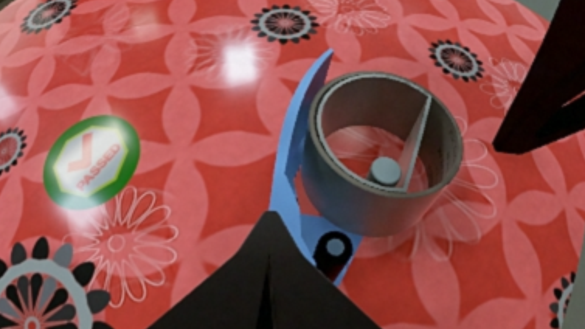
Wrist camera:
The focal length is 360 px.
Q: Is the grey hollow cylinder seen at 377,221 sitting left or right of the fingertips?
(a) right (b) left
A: a
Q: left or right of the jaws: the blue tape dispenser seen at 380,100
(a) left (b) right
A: b
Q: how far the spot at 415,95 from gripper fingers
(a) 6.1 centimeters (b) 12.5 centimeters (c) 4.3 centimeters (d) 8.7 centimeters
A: b
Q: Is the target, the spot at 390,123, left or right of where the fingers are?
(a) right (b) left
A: a
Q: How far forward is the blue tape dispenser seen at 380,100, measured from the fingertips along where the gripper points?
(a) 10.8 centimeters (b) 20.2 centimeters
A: a
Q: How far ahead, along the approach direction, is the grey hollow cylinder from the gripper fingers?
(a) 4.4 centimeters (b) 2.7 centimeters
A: a
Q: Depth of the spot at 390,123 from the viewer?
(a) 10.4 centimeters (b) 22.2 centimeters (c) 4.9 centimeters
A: b
